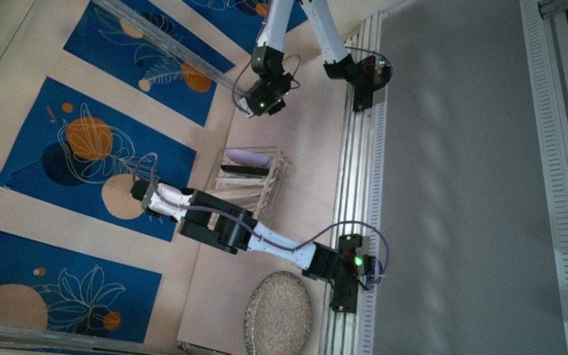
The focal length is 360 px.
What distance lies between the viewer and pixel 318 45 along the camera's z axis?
1.507m

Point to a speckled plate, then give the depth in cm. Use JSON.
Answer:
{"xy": [271, 312], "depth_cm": 108.9}

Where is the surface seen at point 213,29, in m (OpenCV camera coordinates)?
(-0.293, -0.618, 1.522)

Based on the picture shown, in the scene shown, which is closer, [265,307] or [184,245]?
[265,307]

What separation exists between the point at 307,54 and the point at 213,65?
0.464 meters

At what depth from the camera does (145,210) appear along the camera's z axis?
2.820 feet

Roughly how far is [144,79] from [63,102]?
1.110 ft

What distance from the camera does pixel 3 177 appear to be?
44.29 inches

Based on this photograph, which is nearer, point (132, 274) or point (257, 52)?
point (257, 52)

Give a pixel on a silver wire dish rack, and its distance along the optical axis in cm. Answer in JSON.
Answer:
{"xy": [275, 160], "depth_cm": 120.6}

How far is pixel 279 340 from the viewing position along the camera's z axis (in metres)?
1.026

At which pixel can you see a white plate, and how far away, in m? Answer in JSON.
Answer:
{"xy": [238, 180], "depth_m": 1.193}

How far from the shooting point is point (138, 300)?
1340mm

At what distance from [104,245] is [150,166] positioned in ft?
1.155

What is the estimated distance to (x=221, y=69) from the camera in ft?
5.728

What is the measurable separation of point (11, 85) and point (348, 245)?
118.0cm

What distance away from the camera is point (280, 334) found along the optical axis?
3.380 feet

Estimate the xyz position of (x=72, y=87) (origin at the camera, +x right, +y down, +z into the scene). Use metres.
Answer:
(-0.762, -0.325, 1.315)

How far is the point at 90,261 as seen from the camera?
125.3 cm

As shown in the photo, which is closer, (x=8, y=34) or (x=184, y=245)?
(x=8, y=34)
